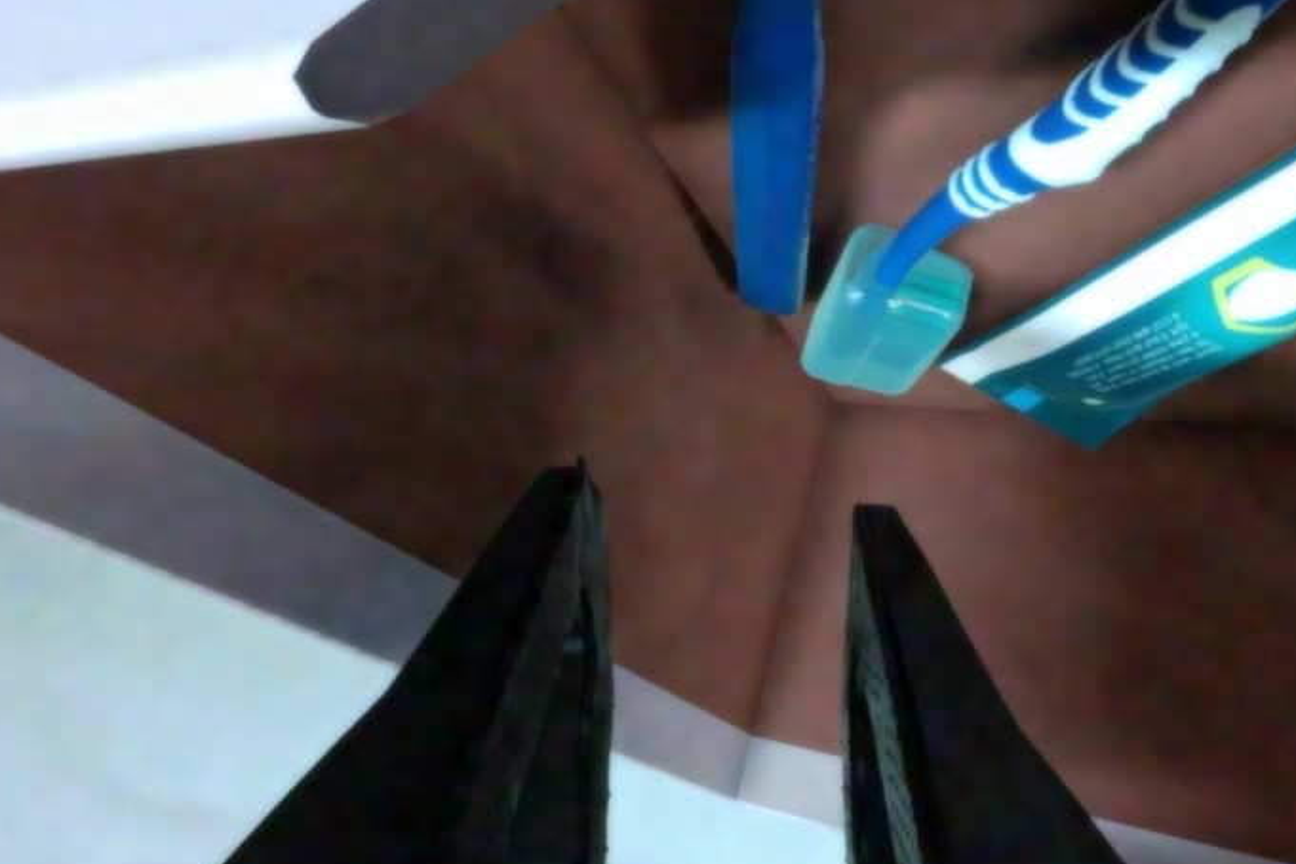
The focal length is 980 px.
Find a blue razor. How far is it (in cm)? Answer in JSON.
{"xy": [771, 244], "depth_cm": 15.5}
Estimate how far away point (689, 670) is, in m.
0.181
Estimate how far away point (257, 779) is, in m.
0.259
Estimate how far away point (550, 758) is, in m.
0.090
